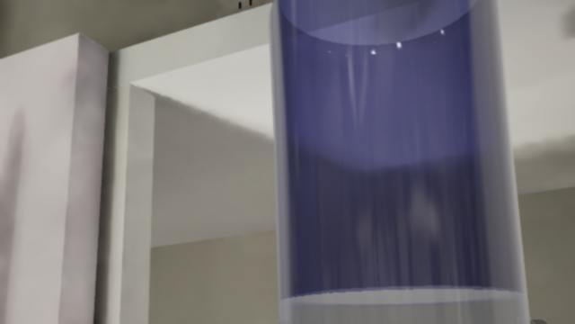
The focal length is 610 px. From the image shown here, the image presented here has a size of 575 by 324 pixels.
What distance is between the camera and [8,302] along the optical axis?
0.775ft

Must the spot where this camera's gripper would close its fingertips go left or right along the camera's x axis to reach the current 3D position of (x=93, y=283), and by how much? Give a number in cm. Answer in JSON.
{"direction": "left", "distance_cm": 10.7}

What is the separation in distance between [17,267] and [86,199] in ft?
0.120

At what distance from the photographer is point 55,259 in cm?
23.2

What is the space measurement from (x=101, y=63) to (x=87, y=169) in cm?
5.1

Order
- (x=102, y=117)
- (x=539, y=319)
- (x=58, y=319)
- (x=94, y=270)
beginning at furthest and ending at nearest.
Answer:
(x=102, y=117), (x=94, y=270), (x=58, y=319), (x=539, y=319)

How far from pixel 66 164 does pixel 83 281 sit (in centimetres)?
4.6

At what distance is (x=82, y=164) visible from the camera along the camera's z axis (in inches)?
9.78

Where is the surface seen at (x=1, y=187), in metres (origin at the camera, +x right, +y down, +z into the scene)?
(-0.120, 0.011, 0.256)

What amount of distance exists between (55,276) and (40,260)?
1.1cm

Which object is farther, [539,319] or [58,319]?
[58,319]

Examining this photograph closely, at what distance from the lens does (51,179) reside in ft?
0.801

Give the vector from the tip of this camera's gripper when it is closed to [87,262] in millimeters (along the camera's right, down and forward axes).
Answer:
(-109, -10, 78)

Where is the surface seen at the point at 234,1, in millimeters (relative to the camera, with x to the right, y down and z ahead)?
(-57, -172, 657)

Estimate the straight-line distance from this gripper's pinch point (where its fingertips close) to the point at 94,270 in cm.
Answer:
13.4

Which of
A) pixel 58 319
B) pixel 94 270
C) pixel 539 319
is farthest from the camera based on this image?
pixel 94 270

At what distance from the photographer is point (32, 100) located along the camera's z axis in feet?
0.860

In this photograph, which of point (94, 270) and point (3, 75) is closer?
point (94, 270)

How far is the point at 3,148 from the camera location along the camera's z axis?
26.2cm

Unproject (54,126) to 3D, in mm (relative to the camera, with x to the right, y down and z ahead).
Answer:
(-96, -15, 252)

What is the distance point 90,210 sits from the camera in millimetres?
248

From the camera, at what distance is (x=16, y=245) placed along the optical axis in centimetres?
24.3

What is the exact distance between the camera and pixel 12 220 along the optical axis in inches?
9.74

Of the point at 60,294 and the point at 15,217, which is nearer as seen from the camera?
the point at 60,294

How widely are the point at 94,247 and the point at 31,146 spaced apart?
0.051 meters

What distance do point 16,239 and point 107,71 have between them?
0.269ft
